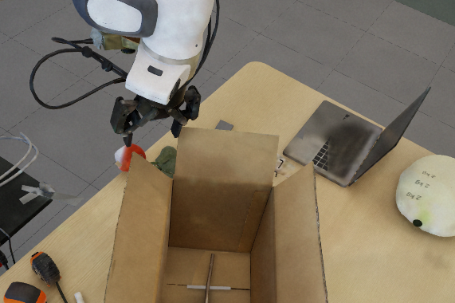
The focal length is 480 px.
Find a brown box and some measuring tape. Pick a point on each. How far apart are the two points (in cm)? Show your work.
Brown box: pixel (261, 271), depth ≈ 98.3 cm
Measuring tape: pixel (48, 273), depth ≈ 102.4 cm
Offset in the image plane ≈ 45.2 cm
Depth offset = 102.4 − 98.3 = 4.1 cm
Straight-line distance = √(offset in the image plane² + depth offset²) = √(45.2² + 4.1²) = 45.4 cm
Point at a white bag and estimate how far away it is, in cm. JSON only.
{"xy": [437, 196], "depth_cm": 128.3}
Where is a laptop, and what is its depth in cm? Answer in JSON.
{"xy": [342, 143], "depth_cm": 141.8}
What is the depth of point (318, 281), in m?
0.753
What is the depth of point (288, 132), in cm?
143.6
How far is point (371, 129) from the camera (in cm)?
146.7
